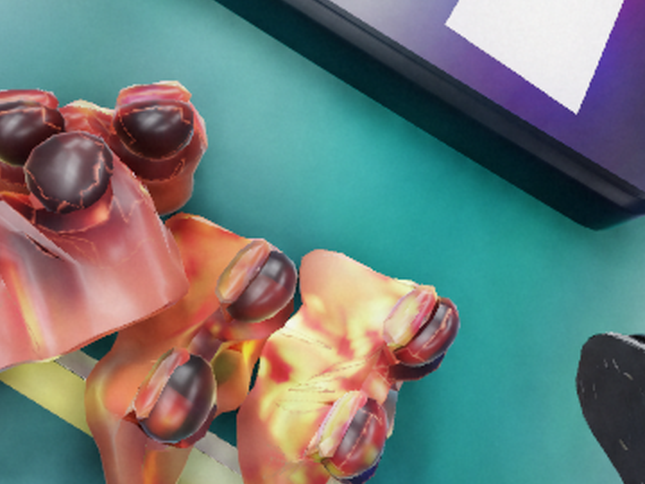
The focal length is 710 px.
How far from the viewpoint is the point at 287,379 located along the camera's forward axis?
0.191 metres

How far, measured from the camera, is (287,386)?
0.619ft

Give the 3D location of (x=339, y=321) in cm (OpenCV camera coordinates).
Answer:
(0.2, 2.2, 19.9)

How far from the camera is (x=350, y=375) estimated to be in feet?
0.590

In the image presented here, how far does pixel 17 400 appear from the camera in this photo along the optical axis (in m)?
0.174

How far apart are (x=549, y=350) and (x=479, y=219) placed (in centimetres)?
4.6

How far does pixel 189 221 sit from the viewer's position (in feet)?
0.630

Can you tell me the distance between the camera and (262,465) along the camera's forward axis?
0.185 m

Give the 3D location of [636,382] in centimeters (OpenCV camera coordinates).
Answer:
(3.2, 1.5, 8.4)

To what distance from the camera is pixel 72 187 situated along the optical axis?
14.6cm

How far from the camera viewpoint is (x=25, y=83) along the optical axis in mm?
199
